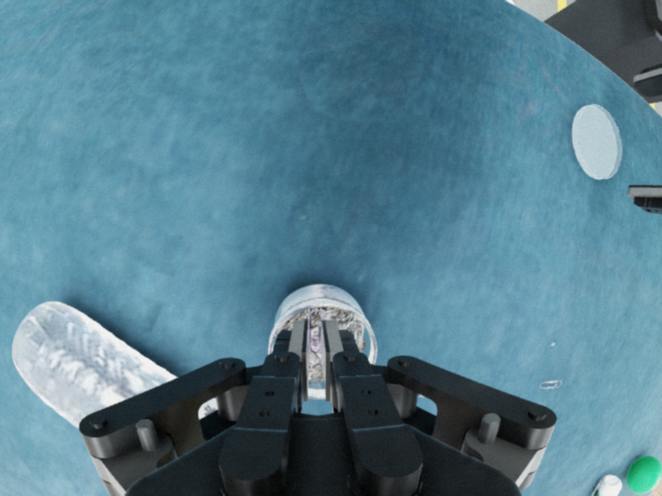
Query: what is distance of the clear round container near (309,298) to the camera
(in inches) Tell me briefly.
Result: Its depth is about 6.9 inches.
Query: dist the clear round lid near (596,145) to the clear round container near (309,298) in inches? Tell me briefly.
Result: About 10.0 inches, straight-line.
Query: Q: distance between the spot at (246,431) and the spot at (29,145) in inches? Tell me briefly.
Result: ~10.3 inches
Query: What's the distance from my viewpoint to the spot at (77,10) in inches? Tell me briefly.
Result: Roughly 6.2 inches from the viewpoint.
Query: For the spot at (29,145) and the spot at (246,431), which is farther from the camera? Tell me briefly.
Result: The spot at (29,145) is the more distant one.
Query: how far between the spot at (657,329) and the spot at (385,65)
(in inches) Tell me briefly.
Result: Roughly 15.8 inches in a straight line.
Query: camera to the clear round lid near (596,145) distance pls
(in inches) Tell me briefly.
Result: The clear round lid near (596,145) sits about 8.1 inches away.
